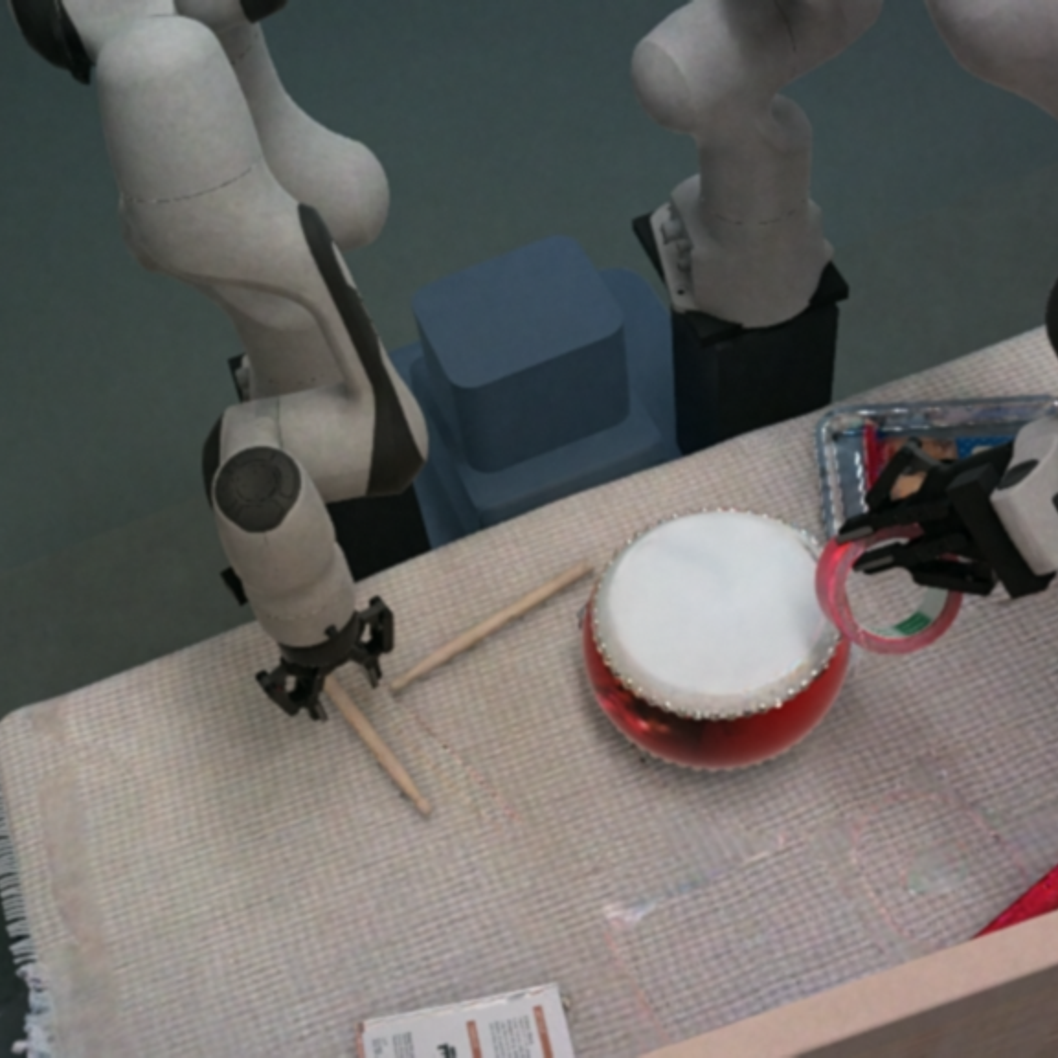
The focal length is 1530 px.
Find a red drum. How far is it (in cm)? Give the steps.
Position in the image: (665, 645)
Opposite edges: (671, 514), (759, 764)
Apparent span = sqrt((759 - 671)**2 + (764 - 514)**2) = 265 px
Physical span ~ 23.7 cm
Distance from the camera = focal length * physical span / apparent span = 1530 * 23.7 / 265 = 136.8 cm
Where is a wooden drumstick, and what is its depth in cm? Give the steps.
Position in the image: (533, 597)
Opposite edges: (389, 688), (591, 563)
Apparent span = sqrt((591 - 389)**2 + (688 - 563)**2) = 238 px
Physical span ~ 23.8 cm
Distance from the camera = focal length * physical span / apparent span = 1530 * 23.8 / 238 = 153.0 cm
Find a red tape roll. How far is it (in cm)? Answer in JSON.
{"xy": [937, 621], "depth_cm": 119.6}
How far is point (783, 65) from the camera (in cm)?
140.0
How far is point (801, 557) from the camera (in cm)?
135.3
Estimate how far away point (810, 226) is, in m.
1.616
